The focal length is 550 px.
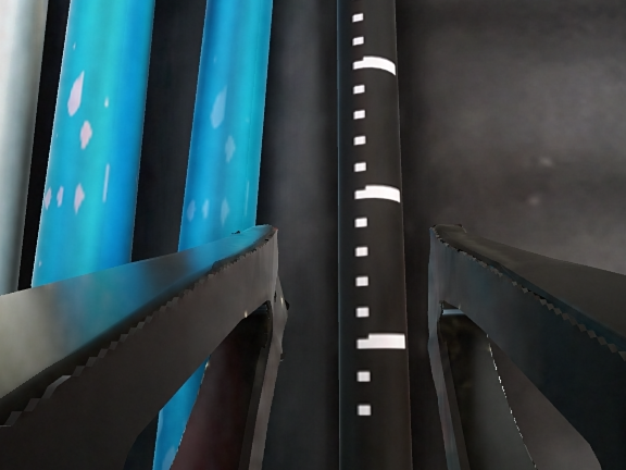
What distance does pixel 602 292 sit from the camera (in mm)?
41

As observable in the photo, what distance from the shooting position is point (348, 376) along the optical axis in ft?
0.324

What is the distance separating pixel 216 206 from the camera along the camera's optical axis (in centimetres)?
10.5

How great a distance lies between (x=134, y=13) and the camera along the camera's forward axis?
0.389 feet

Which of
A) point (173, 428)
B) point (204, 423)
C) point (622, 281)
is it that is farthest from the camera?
point (173, 428)

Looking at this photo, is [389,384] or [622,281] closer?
[622,281]

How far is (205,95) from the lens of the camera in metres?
0.112

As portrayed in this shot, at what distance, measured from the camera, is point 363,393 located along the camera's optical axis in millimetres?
96

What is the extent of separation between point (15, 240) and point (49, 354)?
0.109 metres

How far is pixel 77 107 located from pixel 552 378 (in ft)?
0.334

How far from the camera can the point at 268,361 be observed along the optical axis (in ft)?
0.256

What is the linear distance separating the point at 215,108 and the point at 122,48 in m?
0.025

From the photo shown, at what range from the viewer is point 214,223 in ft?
0.341

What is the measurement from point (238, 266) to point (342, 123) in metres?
0.059

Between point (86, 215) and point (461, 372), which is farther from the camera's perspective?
point (86, 215)

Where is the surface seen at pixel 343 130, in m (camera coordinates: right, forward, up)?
(0.006, 0.111, 0.021)

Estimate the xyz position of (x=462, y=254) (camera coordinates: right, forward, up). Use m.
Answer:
(0.018, 0.064, -0.002)
